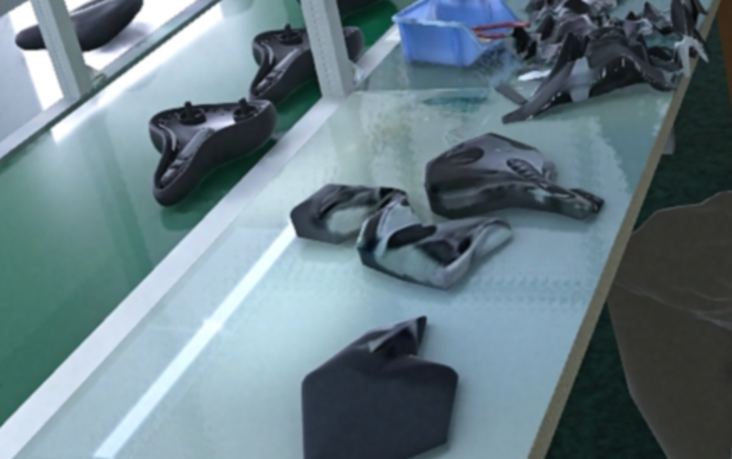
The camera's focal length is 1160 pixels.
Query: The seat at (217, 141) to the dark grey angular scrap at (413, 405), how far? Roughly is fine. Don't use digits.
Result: seventy-one centimetres
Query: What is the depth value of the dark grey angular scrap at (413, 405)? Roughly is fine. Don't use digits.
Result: one hundred four centimetres
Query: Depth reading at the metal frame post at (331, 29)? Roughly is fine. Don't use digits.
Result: one hundred seventy-five centimetres
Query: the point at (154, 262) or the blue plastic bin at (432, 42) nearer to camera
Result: the point at (154, 262)
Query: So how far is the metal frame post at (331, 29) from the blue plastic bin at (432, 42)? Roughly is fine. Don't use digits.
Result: eighteen centimetres
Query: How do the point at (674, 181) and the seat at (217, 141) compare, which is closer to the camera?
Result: the seat at (217, 141)
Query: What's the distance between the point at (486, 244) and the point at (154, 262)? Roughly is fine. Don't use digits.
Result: forty-four centimetres
